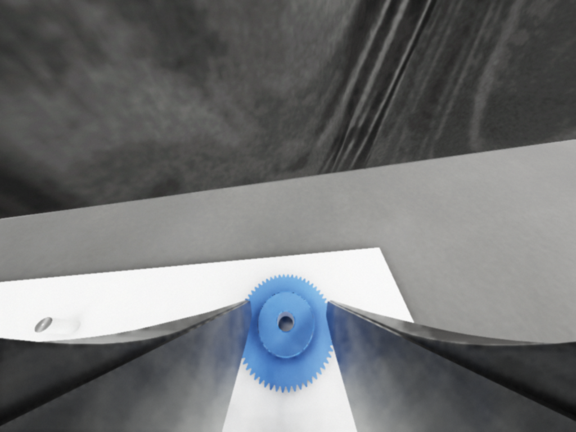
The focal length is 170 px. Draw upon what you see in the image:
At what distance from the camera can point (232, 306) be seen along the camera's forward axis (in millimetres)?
70

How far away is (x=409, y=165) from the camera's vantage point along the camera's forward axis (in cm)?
23.7

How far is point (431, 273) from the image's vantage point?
146 mm

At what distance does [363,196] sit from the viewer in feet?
0.659

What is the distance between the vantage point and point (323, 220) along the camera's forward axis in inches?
7.04

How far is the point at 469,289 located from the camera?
13.8 cm

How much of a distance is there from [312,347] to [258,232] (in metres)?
0.101

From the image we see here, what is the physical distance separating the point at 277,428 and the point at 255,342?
0.040 meters

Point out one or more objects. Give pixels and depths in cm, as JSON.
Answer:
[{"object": "large blue gear", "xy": [295, 297], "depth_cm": 10.9}]

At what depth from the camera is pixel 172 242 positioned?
0.532ft

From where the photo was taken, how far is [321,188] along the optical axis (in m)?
0.208

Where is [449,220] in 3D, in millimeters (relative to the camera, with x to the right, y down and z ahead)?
(169, 4, 181)

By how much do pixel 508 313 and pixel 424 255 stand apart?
61 mm

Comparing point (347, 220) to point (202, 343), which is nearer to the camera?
point (202, 343)

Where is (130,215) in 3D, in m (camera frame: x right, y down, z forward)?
(-0.165, 0.000, 0.181)

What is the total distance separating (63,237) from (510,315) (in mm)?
384

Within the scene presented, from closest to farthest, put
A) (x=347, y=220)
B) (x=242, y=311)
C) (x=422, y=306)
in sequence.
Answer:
(x=242, y=311) < (x=422, y=306) < (x=347, y=220)

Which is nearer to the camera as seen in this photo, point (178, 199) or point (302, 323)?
point (302, 323)
